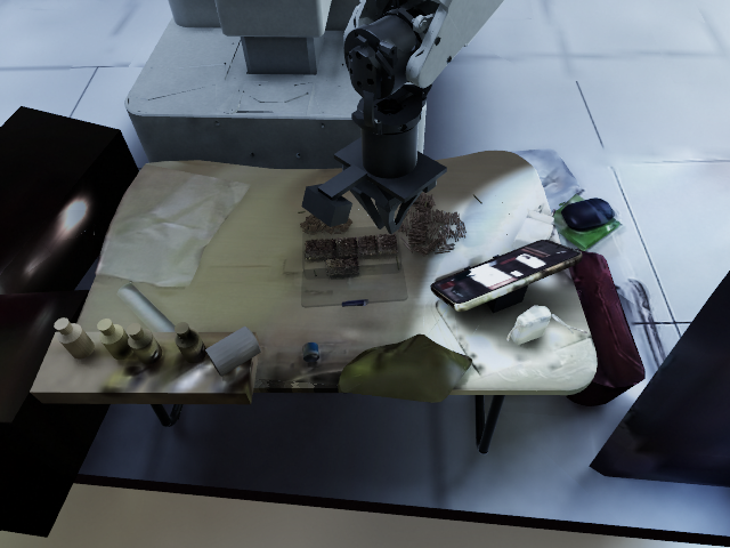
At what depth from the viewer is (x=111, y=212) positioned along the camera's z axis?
1035 millimetres

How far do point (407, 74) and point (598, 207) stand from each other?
68.1 centimetres

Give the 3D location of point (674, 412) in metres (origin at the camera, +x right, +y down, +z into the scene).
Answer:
(0.329, 0.147, 0.585)

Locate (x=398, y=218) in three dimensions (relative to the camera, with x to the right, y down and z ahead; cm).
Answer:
(3.9, -6.4, 63.8)

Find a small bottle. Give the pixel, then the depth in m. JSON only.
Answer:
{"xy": [118, 345], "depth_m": 0.559}

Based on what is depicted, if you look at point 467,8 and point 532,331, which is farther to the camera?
point 532,331

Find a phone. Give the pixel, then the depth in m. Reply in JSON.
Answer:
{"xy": [522, 268], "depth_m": 0.606}

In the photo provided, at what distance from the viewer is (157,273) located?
684 millimetres

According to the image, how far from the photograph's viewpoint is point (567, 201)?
3.465 ft

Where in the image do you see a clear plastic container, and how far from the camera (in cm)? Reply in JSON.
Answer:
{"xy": [335, 288], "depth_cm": 63.3}

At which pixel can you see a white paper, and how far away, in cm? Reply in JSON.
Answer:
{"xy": [164, 214], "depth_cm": 75.0}

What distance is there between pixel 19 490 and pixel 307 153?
0.618m

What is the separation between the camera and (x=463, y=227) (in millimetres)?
715

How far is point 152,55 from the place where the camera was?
99.7cm

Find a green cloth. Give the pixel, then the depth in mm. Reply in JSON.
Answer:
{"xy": [432, 383], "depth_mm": 564}

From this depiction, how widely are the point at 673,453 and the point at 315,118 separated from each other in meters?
0.678

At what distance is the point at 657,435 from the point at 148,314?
0.605 meters

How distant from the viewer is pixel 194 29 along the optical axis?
1.053m

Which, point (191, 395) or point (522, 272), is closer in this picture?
point (191, 395)

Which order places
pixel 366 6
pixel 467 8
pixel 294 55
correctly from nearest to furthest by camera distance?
pixel 467 8 < pixel 366 6 < pixel 294 55

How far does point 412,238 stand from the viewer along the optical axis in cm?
70.3

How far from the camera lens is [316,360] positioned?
1.961 feet
